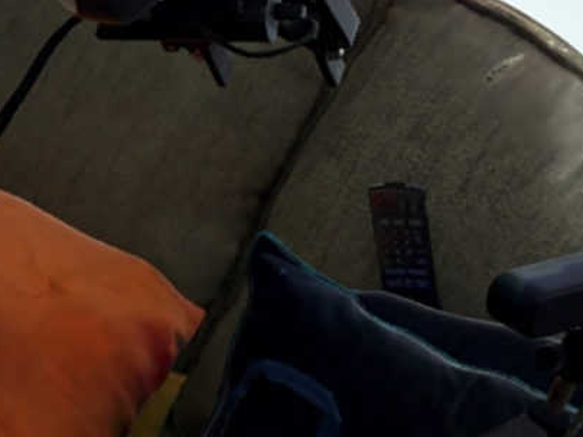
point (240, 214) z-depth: 7 feet.
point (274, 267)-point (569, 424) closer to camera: Point (569, 424).
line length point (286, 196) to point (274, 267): 1 foot.
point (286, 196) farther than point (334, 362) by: 1 foot.
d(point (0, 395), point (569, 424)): 2 feet.
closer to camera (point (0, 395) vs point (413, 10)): Point (0, 395).
